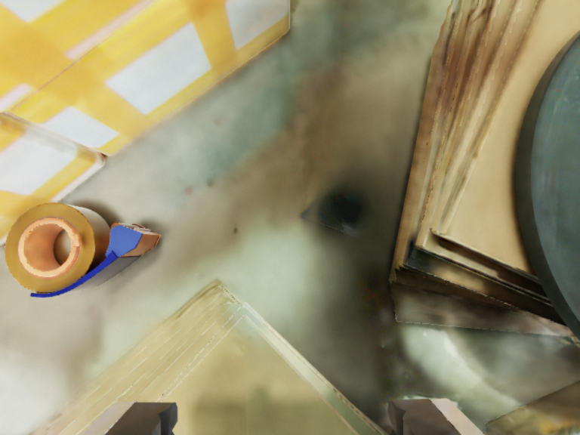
I want to know how far the brown cardboard sheets at <445, 92> is from the camera.
Answer:
about 360 mm
What distance separates the tape dispenser at <29, 243> from the camera?
Answer:
about 400 mm
Where along the depth axis is the spot at pixel <463, 76>, counting from the camera?
Answer:
about 342 mm
Give the depth of the spot at pixel <48, 0> relative to the camera.
Answer:
about 225 mm
Determine the distance from the tape dispenser at <29, 243> to the brown cardboard sheets at <445, 92>.
Answer:
about 547 mm
What is the direct line distance between the spot at pixel <463, 76> and the spot at pixel <431, 244>?
Answer:
about 192 mm
Please report the distance between the lens and the spot at pixel <411, 232>.
Answer:
about 352 mm
Does the spot at pixel <431, 244> appear closer to the camera than the spot at pixel <13, 208> in this picture?
Answer:
yes
